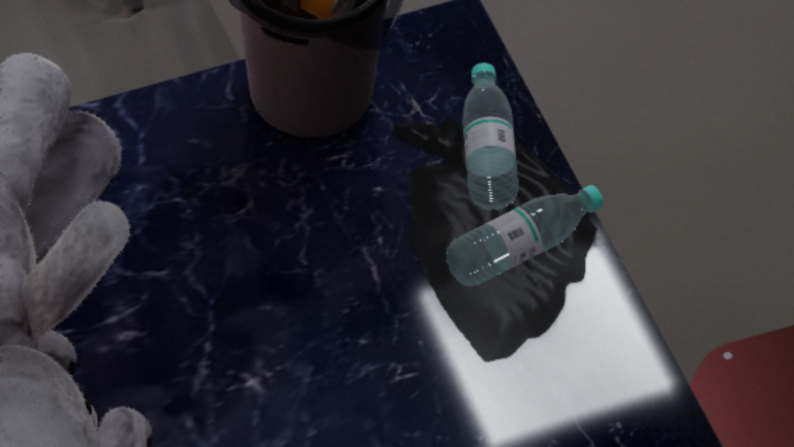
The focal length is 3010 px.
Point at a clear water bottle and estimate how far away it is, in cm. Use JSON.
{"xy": [524, 227], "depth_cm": 369.6}
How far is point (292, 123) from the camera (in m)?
3.846
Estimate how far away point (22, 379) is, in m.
3.386
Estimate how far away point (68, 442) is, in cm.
337.3
